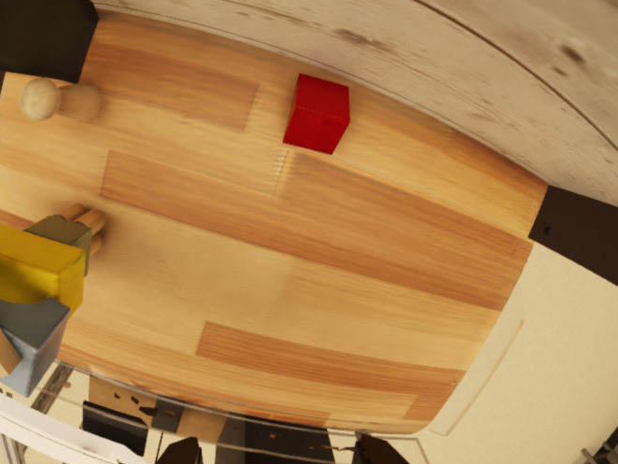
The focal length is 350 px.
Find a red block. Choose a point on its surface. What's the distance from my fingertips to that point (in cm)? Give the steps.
Where the fingertips would meet: pixel (279, 462), depth: about 10.7 cm
Red block: pixel (314, 129), depth: about 18.1 cm
Ahead = object depth - fingertip depth = 18.1 - 10.7 = 7.4 cm
Right of the fingertips: about 2.1 cm
Down from the fingertips: about -13.5 cm
Straight-line distance = sqrt(ahead^2 + right^2 + down^2) = sqrt(7.4^2 + 2.1^2 + (-13.5)^2) = 15.5 cm
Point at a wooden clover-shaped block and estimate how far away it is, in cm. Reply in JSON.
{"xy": [91, 221], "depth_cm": 18.0}
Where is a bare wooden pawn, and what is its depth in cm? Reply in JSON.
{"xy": [42, 92], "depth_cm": 12.6}
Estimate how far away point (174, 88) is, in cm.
18.3
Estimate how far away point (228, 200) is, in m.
0.201
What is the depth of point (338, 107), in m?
0.175
